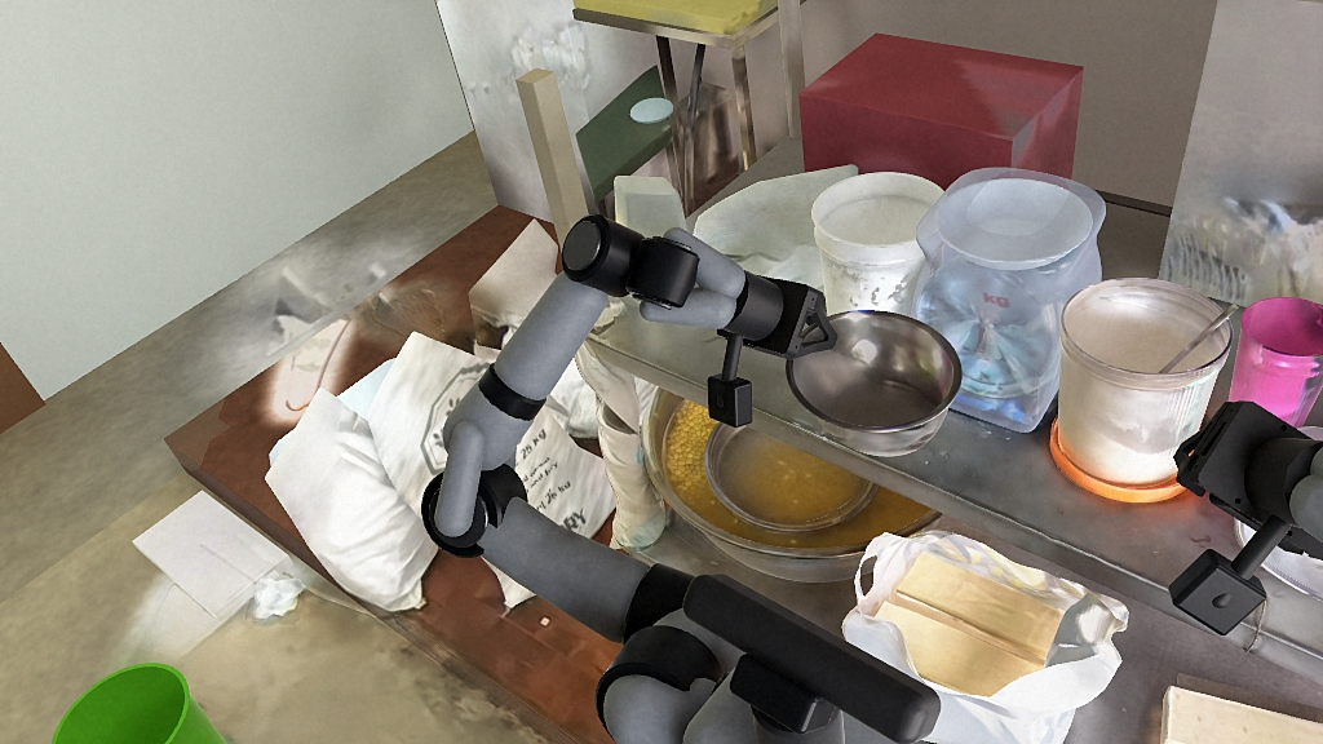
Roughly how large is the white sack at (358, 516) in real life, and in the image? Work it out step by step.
Real size ≈ 52.1 cm
Edge pixels: (298, 422), (417, 606)
Size in the image = √((417 - 298)² + (606 - 422)²) = 219 px
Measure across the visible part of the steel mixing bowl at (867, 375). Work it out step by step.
Real size ≈ 13.9 cm
Edge pixels: (828, 432), (928, 325)
Size in the image = √((928 - 828)² + (432 - 325)²) = 146 px
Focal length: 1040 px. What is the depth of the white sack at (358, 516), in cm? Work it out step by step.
Distance from the camera = focal length × real size / size in the image = 1040 × 52.1 / 219 = 247.4 cm
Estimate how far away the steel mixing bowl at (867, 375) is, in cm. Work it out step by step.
Distance from the camera = focal length × real size / size in the image = 1040 × 13.9 / 146 = 99.0 cm
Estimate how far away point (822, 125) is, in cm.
133.1
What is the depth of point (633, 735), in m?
0.825
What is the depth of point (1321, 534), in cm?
62.1
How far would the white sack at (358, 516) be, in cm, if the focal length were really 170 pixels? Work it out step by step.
Distance from the camera = focal length × real size / size in the image = 170 × 52.1 / 219 = 40.4 cm
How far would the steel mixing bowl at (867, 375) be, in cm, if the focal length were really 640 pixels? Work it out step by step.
Distance from the camera = focal length × real size / size in the image = 640 × 13.9 / 146 = 60.9 cm
